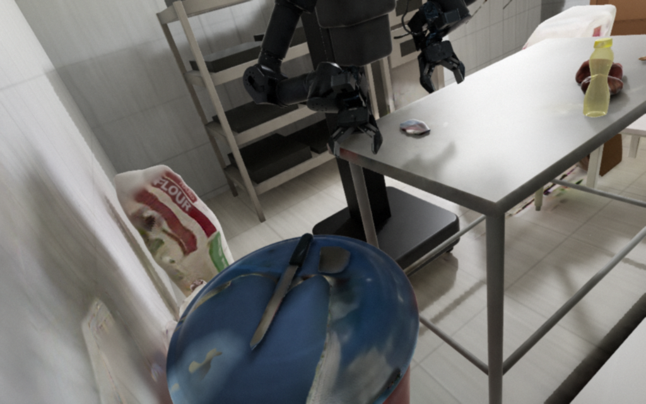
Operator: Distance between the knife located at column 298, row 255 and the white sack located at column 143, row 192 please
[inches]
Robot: 36.7 inches.
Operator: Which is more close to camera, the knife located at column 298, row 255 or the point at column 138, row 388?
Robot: The point at column 138, row 388.
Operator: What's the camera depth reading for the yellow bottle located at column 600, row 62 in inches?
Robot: 31.4 inches.
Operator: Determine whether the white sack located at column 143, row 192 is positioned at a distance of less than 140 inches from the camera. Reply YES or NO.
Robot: YES.
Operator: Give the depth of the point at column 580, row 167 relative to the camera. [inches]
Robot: 83.7 inches.
